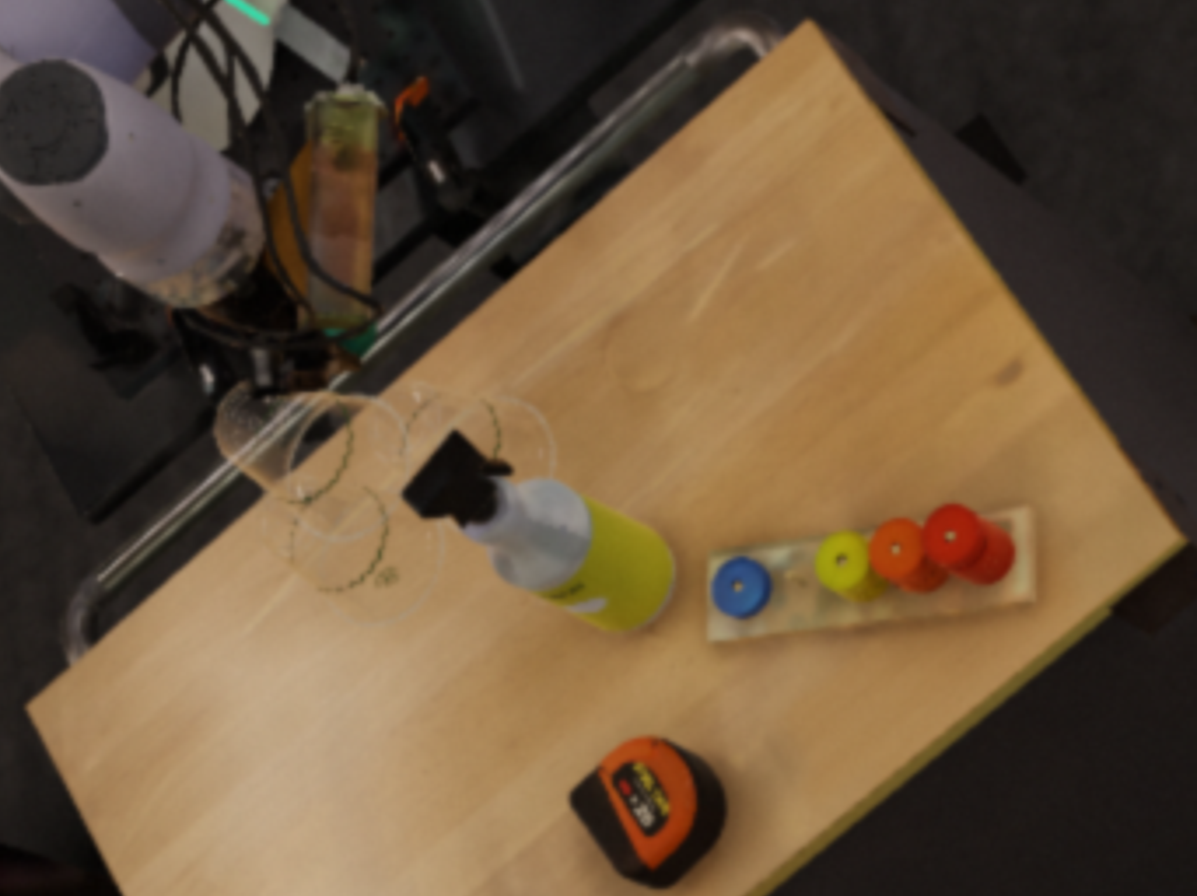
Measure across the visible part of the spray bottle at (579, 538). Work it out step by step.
Physical size ≈ 6.7 cm
Opposite edges: (547, 601), (598, 503)
Apparent size = √((598 − 547)² + (601 − 503)²) = 110 px
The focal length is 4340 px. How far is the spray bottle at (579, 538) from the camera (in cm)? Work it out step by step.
Depth = focal length × physical size / apparent size = 4340 × 6.7 / 110 = 264.3 cm
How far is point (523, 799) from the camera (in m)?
2.713
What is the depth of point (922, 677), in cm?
259.5
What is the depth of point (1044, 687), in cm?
260.4
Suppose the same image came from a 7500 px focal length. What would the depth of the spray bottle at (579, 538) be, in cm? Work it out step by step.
Depth = focal length × physical size / apparent size = 7500 × 6.7 / 110 = 456.8 cm
